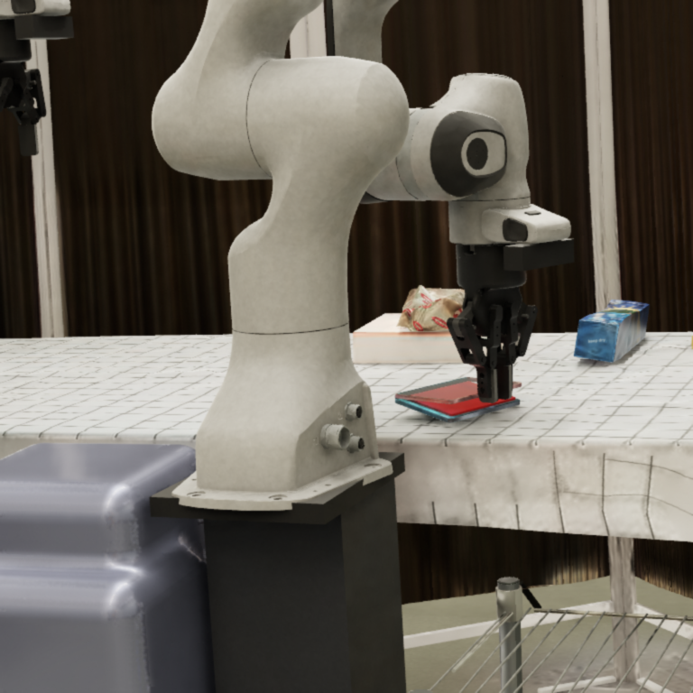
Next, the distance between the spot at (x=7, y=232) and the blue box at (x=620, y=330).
1.15 m

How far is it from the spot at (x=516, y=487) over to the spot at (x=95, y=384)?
0.71 m

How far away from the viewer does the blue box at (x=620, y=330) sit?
2.26 m

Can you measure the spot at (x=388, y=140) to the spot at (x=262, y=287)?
0.18 m

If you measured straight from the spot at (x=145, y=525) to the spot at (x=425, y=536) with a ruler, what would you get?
1.46 m

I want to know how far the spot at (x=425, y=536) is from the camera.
3.04 m

